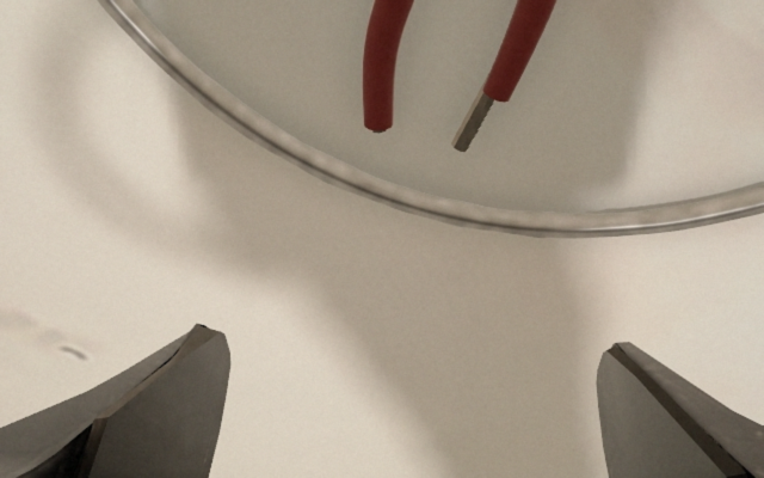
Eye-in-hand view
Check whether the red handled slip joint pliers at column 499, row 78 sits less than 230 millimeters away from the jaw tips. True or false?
true
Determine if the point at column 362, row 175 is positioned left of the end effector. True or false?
true
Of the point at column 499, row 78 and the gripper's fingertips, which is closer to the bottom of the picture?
the gripper's fingertips
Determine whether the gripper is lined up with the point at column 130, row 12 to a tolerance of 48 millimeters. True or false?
false
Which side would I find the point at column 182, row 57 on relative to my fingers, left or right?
left
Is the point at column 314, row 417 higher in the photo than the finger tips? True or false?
false
